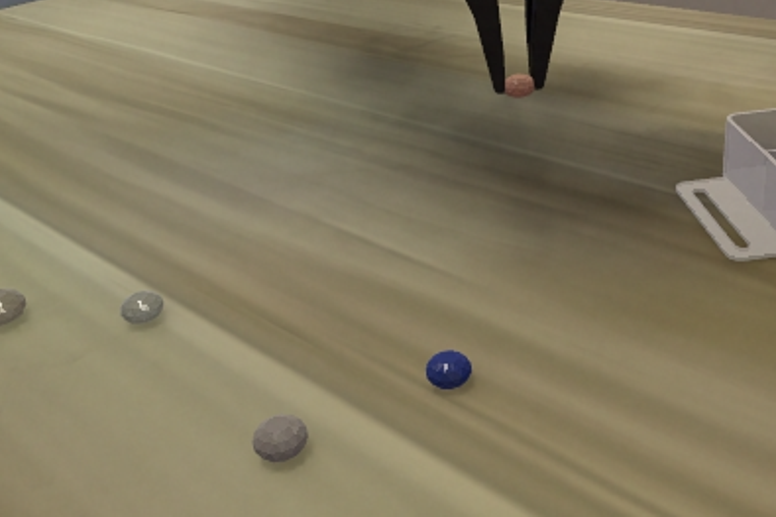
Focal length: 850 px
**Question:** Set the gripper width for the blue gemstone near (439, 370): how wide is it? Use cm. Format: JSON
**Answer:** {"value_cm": 1.1}

